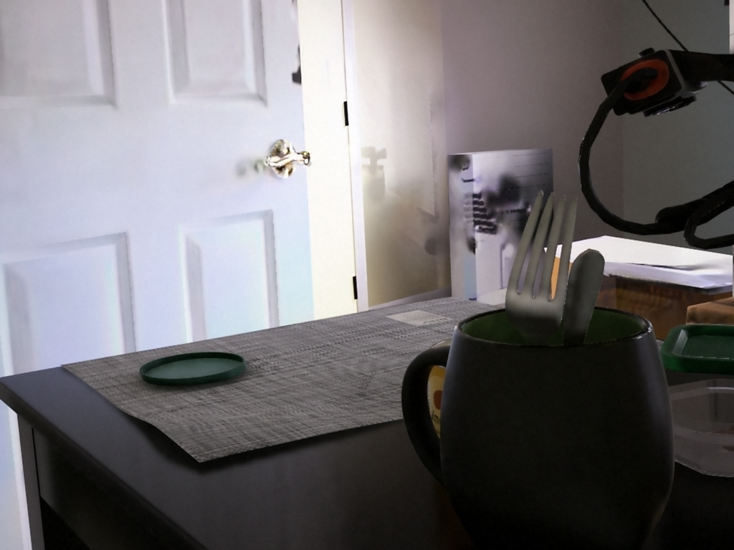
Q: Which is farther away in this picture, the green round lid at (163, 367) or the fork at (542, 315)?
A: the green round lid
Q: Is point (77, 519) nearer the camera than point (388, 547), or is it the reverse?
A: point (388, 547)
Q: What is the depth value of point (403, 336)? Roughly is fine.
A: 35 in
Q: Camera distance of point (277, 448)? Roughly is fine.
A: 24 in
